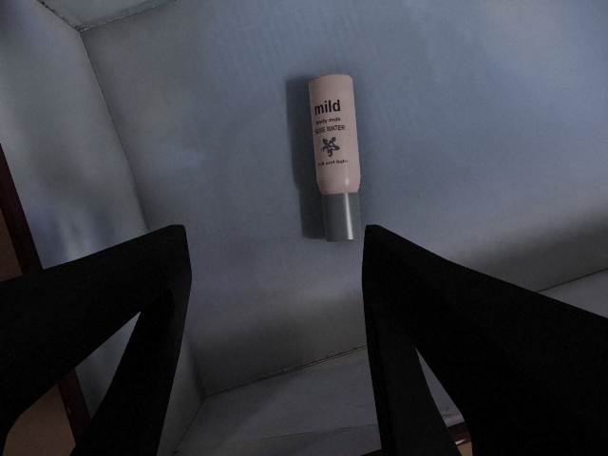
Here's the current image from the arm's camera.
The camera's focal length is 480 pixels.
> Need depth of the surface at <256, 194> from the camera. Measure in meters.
0.224
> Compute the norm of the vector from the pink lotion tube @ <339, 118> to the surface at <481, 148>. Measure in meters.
0.071
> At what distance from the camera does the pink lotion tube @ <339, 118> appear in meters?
0.204
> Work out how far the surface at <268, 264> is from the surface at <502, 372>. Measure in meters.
0.191
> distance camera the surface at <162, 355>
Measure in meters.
0.085
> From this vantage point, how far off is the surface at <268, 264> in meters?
0.225
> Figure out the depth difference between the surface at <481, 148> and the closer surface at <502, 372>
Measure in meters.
0.187
